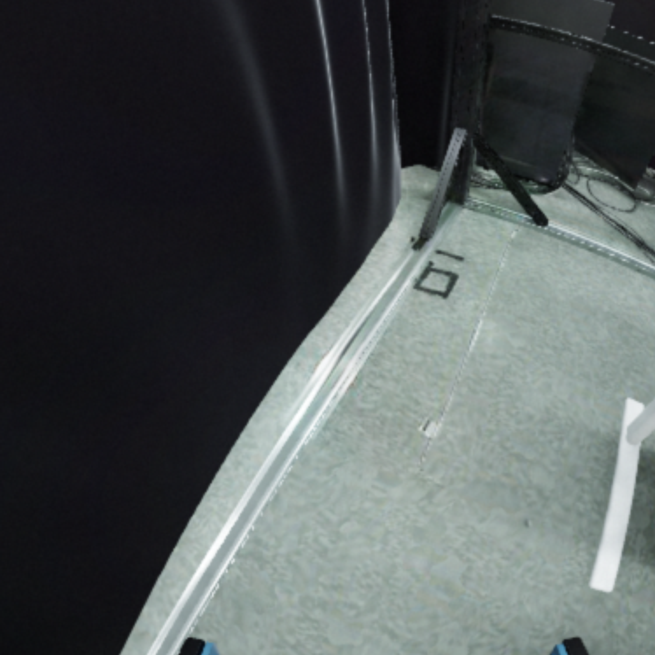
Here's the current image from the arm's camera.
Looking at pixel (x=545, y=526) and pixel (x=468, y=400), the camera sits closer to pixel (x=545, y=526).
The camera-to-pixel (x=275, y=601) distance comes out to 70.6 centimeters.
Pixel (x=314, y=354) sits 110.4 centimeters from the camera.
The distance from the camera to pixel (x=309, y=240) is 87.6 centimeters.
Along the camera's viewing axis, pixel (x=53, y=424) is 44.4 centimeters out.
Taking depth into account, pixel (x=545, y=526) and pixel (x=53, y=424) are 93.5 centimeters apart.
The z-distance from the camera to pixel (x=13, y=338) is 36.1 centimeters.
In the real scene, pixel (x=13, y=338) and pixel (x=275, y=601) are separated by 69.7 centimeters, point to point.
